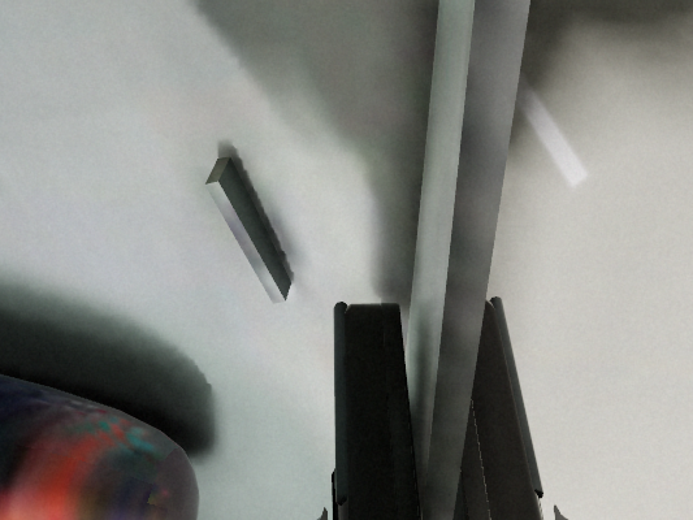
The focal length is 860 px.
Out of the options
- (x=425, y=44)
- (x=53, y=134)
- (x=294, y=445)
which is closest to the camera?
(x=425, y=44)

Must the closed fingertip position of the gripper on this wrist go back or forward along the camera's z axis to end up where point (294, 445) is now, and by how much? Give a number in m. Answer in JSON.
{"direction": "forward", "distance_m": 0.036}

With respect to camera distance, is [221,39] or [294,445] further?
[294,445]

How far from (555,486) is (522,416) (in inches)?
3.41

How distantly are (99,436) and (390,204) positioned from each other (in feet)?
0.194

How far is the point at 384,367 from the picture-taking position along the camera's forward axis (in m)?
0.082

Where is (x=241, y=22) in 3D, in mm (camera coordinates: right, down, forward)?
(-11, -25, 90)

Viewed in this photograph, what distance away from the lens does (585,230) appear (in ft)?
0.386

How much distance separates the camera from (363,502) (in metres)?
0.070

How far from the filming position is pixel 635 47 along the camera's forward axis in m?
0.099

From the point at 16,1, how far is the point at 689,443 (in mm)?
120

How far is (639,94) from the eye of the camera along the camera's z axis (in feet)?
0.338

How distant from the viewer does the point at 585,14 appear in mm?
98

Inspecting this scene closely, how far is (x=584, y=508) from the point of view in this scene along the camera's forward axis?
158 millimetres

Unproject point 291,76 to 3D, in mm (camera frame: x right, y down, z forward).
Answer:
(-6, -20, 92)

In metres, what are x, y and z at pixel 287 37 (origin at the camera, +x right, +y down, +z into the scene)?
(-0.006, -0.023, 0.089)

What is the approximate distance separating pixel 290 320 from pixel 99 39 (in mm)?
44

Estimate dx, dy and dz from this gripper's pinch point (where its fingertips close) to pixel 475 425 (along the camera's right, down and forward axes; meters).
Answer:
(0.004, 0.003, -0.022)

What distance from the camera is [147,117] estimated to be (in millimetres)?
103

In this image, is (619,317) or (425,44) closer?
(425,44)

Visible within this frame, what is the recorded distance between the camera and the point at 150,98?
10.1 centimetres

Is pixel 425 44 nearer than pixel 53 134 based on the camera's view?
Yes

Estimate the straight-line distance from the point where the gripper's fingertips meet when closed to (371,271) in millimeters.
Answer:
15

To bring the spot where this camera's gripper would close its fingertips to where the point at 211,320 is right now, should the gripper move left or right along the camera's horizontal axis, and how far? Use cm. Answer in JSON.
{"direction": "left", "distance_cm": 2.7}

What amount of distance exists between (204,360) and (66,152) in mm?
37

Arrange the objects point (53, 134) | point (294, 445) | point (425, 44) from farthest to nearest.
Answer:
point (294, 445) > point (53, 134) > point (425, 44)
